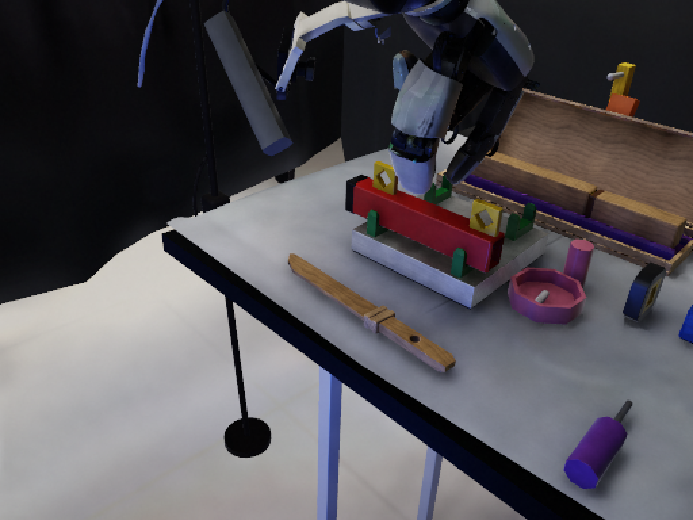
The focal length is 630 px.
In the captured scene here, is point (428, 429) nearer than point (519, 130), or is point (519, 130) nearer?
point (428, 429)

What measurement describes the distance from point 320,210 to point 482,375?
27.1cm

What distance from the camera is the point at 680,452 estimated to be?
0.387 metres

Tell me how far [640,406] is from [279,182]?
2110 millimetres

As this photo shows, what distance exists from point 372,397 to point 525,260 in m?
0.203

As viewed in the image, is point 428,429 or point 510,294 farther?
point 510,294

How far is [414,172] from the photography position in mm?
461

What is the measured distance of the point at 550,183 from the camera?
0.631m

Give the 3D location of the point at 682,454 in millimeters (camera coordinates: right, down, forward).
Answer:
(206, 119, 386)

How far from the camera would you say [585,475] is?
35.6cm

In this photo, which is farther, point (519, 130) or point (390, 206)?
point (519, 130)

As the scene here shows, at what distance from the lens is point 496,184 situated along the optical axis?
2.200ft

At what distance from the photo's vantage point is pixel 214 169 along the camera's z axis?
105.6cm

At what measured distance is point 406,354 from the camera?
1.500ft

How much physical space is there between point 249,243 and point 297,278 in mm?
74

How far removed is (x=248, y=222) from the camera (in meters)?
0.617

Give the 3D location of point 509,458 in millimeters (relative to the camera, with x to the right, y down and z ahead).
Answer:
(98, 119, 379)
